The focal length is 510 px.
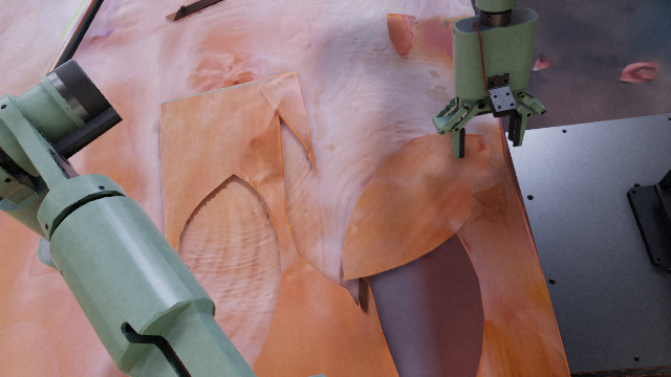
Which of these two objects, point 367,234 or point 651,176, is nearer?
point 367,234

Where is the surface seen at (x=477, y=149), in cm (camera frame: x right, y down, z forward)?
(20.9, -5.8, 75.3)

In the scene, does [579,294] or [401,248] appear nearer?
[401,248]

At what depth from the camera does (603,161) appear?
3.658 ft

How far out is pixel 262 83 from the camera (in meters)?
0.822

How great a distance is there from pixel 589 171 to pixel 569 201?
3.50 inches

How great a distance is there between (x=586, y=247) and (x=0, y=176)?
1.009m

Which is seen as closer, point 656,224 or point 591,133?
point 656,224

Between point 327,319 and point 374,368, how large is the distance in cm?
8.1

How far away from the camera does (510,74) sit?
64.3 centimetres

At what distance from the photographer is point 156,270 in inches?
11.48

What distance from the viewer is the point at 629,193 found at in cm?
105.8

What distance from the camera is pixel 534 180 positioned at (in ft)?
3.664

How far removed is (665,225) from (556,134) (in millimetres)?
288

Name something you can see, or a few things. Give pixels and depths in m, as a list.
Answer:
- dark rectangular bar (208,3): 0.934 m
- reddish brown scrap (398,37): 0.857 m
- orange sheet (350,347): 0.623 m

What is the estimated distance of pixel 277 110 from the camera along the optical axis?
31.30 inches

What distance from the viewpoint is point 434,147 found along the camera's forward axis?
0.755 m

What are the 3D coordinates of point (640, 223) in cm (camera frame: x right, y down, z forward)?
(61.0, 7.0, 102.8)
